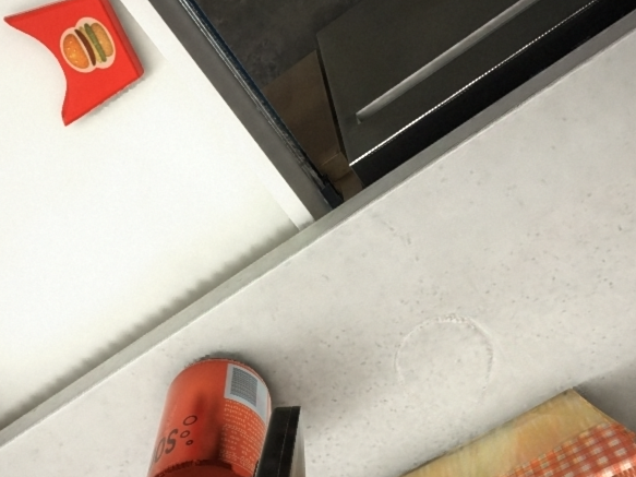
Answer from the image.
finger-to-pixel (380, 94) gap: 43.2 cm
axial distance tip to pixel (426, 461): 29.5 cm
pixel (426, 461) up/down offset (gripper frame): down: 17.3 cm
